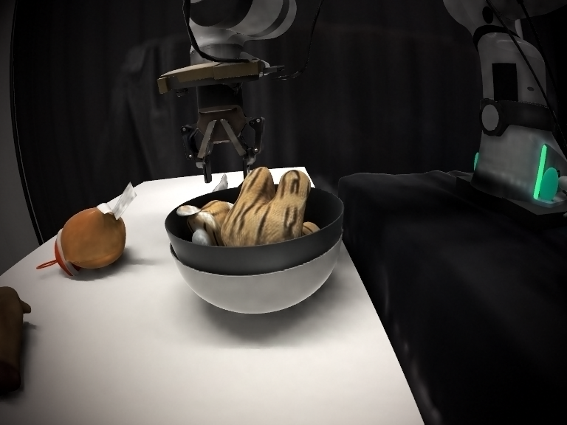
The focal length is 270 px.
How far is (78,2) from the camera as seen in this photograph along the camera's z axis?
0.794 meters

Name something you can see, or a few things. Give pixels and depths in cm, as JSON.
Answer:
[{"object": "grey bowl", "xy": [271, 296], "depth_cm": 19.7}]

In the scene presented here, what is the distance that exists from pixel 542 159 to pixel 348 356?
0.351 meters

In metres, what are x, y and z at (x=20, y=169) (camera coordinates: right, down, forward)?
(-1.665, -0.273, 1.096)

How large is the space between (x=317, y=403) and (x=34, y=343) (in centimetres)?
28.8

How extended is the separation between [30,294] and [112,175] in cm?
107.2

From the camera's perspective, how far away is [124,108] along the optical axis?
1.017 meters

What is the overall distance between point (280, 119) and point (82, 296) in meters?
0.969

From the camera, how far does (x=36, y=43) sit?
33.21 inches

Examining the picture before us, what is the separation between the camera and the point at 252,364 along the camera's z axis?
0.184 meters

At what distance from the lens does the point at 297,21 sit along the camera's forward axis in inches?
35.94

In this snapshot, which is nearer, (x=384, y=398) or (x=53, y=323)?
(x=384, y=398)

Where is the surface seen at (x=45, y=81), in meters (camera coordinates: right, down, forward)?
(-1.314, -0.723, 0.934)

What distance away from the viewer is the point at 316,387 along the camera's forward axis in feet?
0.524

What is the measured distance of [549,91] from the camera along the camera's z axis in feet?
2.976

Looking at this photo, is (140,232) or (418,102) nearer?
(140,232)

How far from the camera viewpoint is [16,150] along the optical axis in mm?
1053

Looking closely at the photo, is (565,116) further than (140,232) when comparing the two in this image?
No
